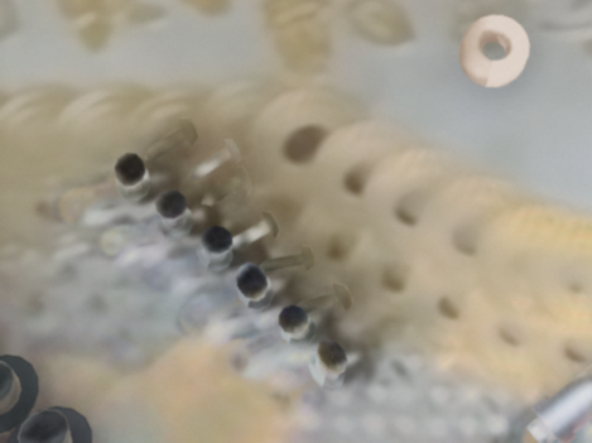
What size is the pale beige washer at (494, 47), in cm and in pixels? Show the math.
Real size ≈ 1.4 cm
Edges: (482, 85), (505, 16)
Size in pixels = √((505 - 482)² + (85 - 16)²) = 73 px
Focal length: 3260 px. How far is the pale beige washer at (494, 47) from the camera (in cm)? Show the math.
Distance from the camera = focal length · real size / size in pixels = 3260 · 1.4 / 73 = 62.5 cm
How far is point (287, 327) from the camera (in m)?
0.570
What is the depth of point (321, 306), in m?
0.581
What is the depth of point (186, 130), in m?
0.590
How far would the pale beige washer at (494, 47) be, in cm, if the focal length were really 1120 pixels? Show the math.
Distance from the camera = focal length · real size / size in pixels = 1120 · 1.4 / 73 = 21.5 cm
